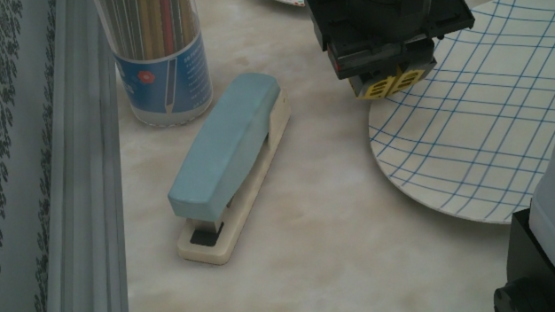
Identify the one closer to the camera: pixel (78,142) or pixel (247,274). Reply in plain English.
Answer: That's pixel (247,274).
How far back from the lens is pixel (303,178) (inches)? Reply in plain English.
Answer: Maybe 24.2in.
What's the depth to pixel (527,160) (inches)? Reply in plain English.
Answer: 22.3in, roughly.
I want the one farther from the camera, pixel (81,270) or pixel (387,19). Reply in plain English.
Answer: Pixel (81,270) is farther.
How far does pixel (406,74) lie from the point of view of this shot (inches)? Reply in plain English.
Answer: 23.8in or so.
